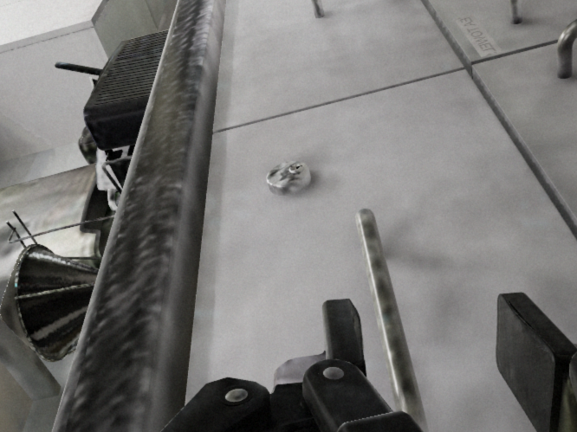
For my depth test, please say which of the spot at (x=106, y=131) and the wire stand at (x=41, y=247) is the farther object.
spot at (x=106, y=131)
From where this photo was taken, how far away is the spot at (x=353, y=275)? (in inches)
10.5
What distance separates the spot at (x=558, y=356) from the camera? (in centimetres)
13.0
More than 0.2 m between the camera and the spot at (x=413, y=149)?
yes
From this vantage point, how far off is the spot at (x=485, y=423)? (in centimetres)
19.9
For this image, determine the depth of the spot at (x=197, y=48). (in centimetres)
49.9
